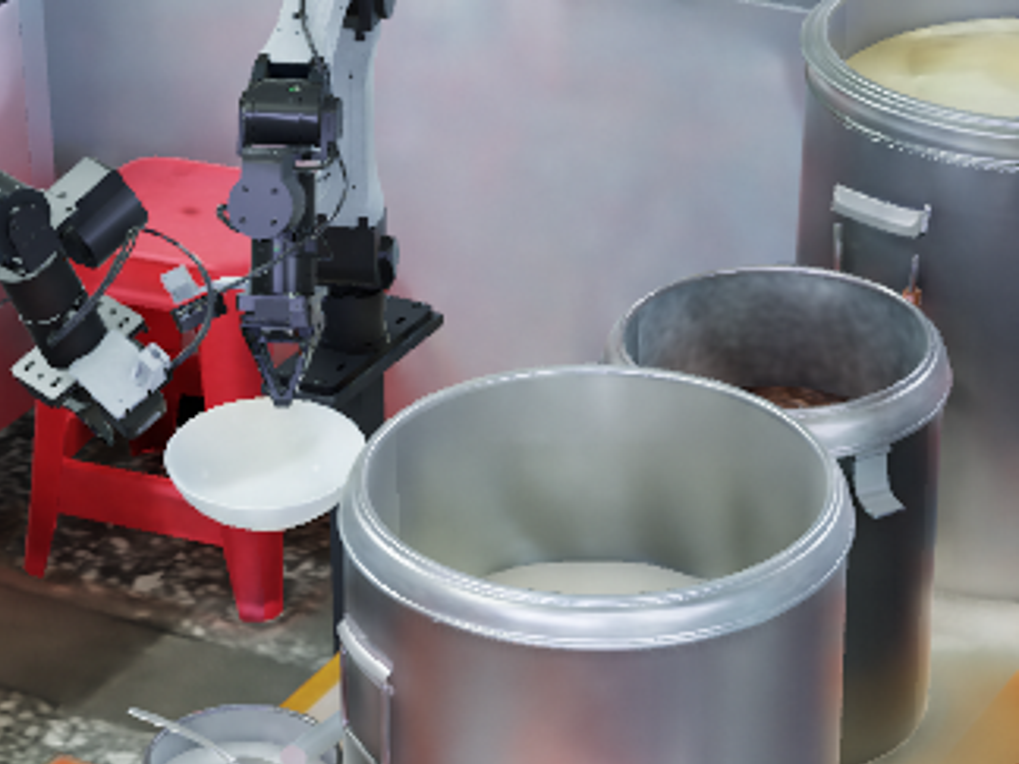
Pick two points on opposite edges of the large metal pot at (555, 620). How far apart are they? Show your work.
Real span: about 37.6 cm
Edges: (340, 635), (842, 635)
Span in the image = 842 - 340 = 502 px
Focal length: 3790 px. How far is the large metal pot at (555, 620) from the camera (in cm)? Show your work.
Distance from the camera = focal length * real span / span in the image = 3790 * 37.6 / 502 = 283.9 cm
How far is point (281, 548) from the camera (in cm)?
464.3
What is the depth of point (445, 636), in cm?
277.5
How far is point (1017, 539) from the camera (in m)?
3.398
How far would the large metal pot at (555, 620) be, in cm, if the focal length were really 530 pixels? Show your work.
Distance from the camera = focal length * real span / span in the image = 530 * 37.6 / 502 = 39.7 cm
